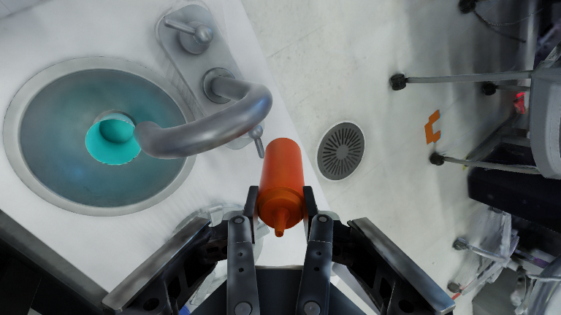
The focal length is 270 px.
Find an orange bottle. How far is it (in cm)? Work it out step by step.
Pixel: (277, 173)
Edge pixels: (259, 183), (304, 183)
Span in pixels = 304 - 259 = 45 px
True span ≈ 3.3 cm
Depth = focal length · true span / span in pixels = 270 · 3.3 / 45 = 19.8 cm
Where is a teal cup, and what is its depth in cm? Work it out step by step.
Pixel: (101, 144)
Edge pixels: (104, 116), (118, 165)
Span in pixels = √((118 - 104)² + (165 - 116)²) = 51 px
True span ≈ 5.2 cm
Depth = focal length · true span / span in pixels = 270 · 5.2 / 51 = 27.5 cm
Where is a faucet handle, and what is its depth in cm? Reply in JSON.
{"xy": [195, 33], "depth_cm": 22.8}
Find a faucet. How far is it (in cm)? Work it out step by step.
Pixel: (249, 110)
Edge pixels: (148, 154), (264, 85)
Span in pixels = √((264 - 148)² + (154 - 85)²) = 135 px
True span ≈ 8.8 cm
Depth = focal length · true span / span in pixels = 270 · 8.8 / 135 = 17.6 cm
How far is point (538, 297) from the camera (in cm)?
145.2
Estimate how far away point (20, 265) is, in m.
0.569
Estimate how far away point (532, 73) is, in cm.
74.0
